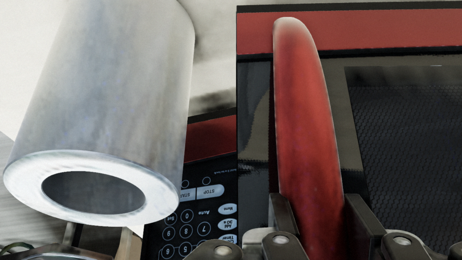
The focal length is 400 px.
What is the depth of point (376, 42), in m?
0.257
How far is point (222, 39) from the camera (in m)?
0.344
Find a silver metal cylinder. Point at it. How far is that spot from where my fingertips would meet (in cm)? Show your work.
Where the fingertips would meet: pixel (312, 214), depth: about 17.2 cm
Silver metal cylinder: pixel (127, 133), depth: about 22.4 cm
Ahead = object depth - fingertip depth = 22.4 - 17.2 = 5.2 cm
Right of the fingertips: about -9.2 cm
Down from the fingertips: about -3.4 cm
Distance = sqrt(ahead^2 + right^2 + down^2) = sqrt(5.2^2 + (-9.2)^2 + (-3.4)^2) = 11.1 cm
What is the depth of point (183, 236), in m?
0.331
